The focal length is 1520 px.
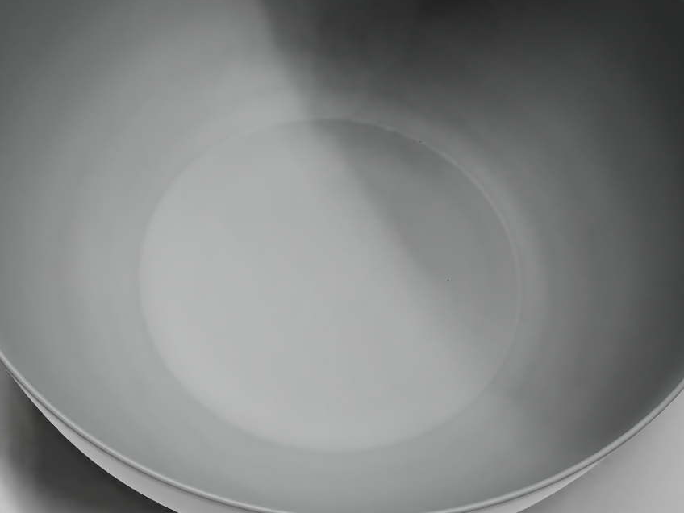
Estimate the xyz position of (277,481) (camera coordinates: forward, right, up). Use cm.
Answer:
(33.2, -1.4, -4.9)

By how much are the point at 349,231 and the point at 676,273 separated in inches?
3.14

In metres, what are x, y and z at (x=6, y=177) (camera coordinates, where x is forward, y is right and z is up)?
(0.341, -0.075, 0.018)

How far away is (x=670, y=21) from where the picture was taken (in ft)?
1.126

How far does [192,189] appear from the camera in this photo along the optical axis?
0.374m

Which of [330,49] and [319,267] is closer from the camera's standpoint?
[319,267]

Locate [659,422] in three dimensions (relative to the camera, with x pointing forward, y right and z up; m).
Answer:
(0.357, 0.074, -0.039)

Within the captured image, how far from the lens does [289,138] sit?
0.384 metres

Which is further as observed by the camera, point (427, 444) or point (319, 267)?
point (319, 267)

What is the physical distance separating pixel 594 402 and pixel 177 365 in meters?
0.095

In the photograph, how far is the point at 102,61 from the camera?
0.366 metres

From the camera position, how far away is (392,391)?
0.350 meters

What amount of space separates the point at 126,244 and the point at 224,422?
5.1 centimetres

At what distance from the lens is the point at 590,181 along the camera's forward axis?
0.369m

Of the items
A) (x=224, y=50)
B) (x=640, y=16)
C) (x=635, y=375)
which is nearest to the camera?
(x=635, y=375)

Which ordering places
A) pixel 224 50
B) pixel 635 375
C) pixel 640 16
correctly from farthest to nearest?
pixel 224 50 > pixel 640 16 > pixel 635 375

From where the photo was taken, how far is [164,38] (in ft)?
1.232

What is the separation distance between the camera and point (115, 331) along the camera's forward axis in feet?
1.147

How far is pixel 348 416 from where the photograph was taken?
346 millimetres

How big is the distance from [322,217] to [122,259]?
50 mm

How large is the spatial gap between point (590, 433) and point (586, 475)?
0.028 meters

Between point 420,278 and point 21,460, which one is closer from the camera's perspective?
point 21,460

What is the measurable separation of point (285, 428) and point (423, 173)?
0.078m
